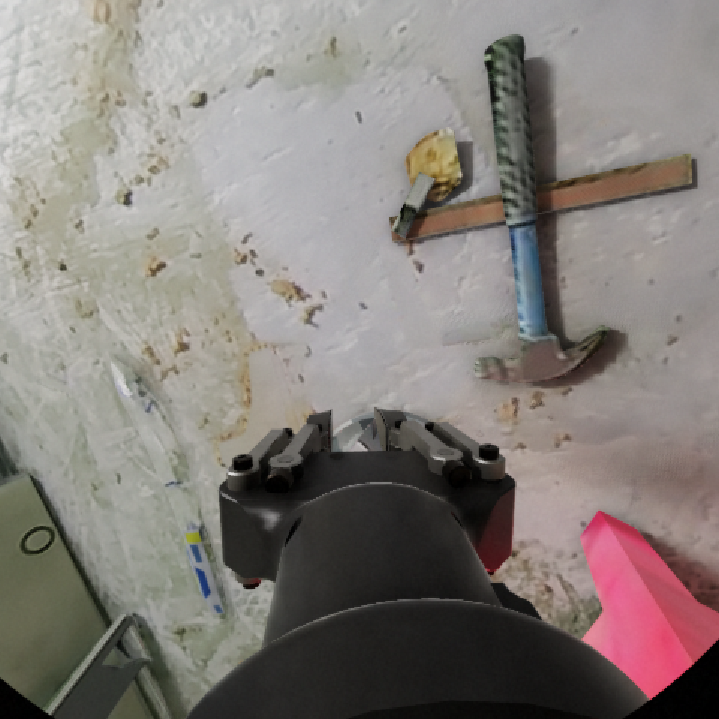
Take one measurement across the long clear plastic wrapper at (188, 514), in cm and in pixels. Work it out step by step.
Real span: about 34.2 cm
Endpoints: (127, 365), (227, 609)
Span in pixels = sqrt((227 - 127)^2 + (609 - 365)^2) = 264 px
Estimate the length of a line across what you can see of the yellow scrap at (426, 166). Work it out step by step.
Real span: about 4.6 cm
Endpoints: (407, 170), (459, 161)
Span in pixels = sqrt((459 - 407)^2 + (170 - 161)^2) = 53 px
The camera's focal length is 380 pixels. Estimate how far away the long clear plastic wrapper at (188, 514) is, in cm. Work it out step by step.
Distance = focal length * real span / span in pixels = 380 * 34.2 / 264 = 49.2 cm
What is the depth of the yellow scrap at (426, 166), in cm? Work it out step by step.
Distance = focal length * real span / span in pixels = 380 * 4.6 / 53 = 33.0 cm
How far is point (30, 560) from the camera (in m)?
0.540
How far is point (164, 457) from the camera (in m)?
0.489
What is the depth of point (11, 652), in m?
0.497
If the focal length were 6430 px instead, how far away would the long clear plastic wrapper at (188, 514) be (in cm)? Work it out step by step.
Distance = focal length * real span / span in pixels = 6430 * 34.2 / 264 = 833.0 cm
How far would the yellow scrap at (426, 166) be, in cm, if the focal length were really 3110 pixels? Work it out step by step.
Distance = focal length * real span / span in pixels = 3110 * 4.6 / 53 = 269.9 cm
